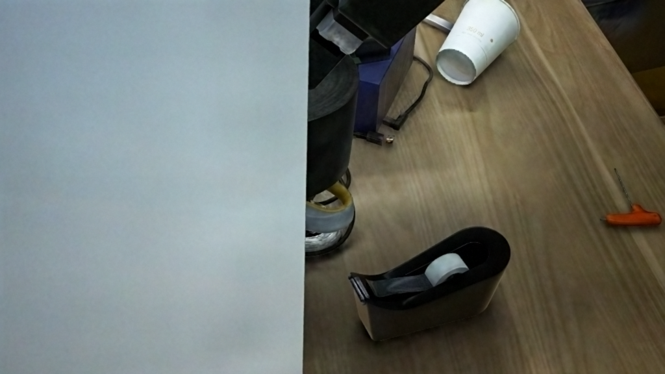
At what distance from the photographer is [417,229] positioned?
2.858 feet

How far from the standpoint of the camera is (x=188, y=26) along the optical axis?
271 millimetres

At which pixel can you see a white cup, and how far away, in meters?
(484, 24), 1.041 meters

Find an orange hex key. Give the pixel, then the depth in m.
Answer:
(641, 218), 0.882 m

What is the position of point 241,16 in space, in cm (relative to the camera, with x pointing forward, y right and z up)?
(27.0, -3.1, 5.8)

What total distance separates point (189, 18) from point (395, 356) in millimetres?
540

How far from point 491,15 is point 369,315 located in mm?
504

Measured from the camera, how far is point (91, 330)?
0.39m

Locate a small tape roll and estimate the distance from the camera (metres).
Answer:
(445, 269), 0.747 metres

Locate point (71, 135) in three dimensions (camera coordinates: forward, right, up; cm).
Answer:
(30.3, -10.0, 2.0)

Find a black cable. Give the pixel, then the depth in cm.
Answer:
(396,122), 98.8 cm

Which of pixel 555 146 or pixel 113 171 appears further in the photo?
pixel 555 146

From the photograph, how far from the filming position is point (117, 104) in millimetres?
293

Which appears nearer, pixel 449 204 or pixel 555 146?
pixel 449 204

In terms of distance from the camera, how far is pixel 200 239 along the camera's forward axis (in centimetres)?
34.7

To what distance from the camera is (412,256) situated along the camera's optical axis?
84.3cm

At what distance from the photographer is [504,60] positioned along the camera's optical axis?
3.644 ft

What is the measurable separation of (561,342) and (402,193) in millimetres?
246

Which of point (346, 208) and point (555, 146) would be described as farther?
point (555, 146)

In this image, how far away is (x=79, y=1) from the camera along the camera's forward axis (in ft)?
0.86

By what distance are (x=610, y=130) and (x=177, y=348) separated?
75.9 centimetres
